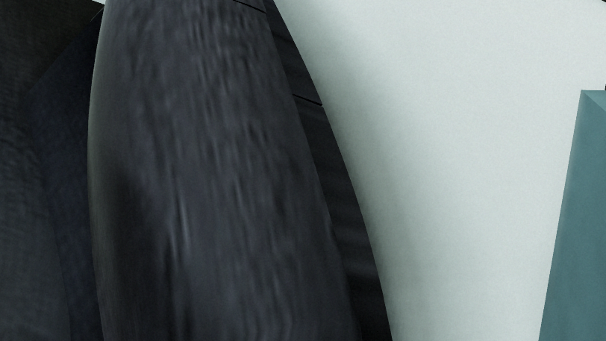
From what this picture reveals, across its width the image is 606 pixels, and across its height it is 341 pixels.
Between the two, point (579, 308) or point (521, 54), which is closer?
point (579, 308)

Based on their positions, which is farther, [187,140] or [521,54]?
[521,54]

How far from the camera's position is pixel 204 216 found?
78mm

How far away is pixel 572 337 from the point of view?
0.068 meters

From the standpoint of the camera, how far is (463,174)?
125 millimetres

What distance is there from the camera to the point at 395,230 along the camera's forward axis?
12.1 cm

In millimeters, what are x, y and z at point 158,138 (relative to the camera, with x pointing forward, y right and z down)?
(82, -14, -3)

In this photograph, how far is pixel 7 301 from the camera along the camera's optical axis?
9.8 centimetres

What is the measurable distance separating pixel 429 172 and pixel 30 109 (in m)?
0.057

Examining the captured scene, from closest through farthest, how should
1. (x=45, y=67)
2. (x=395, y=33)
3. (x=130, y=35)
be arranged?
(x=130, y=35)
(x=45, y=67)
(x=395, y=33)

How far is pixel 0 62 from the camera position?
0.374 ft

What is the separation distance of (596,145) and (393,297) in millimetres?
56

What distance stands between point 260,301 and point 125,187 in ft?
0.063

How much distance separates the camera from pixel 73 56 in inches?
4.25

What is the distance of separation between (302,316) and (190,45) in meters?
0.030

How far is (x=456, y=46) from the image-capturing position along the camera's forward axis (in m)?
0.136

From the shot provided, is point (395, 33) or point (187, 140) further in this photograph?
point (395, 33)

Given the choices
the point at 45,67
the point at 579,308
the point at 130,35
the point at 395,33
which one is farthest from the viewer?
the point at 395,33

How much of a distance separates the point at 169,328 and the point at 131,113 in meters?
0.023

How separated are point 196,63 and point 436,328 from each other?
0.052m

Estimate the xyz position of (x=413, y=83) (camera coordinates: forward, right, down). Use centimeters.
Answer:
(13.2, 1.7, -1.3)

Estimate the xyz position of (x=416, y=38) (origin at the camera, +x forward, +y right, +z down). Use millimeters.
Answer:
(136, 18, -21)

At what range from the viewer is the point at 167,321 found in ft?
0.249
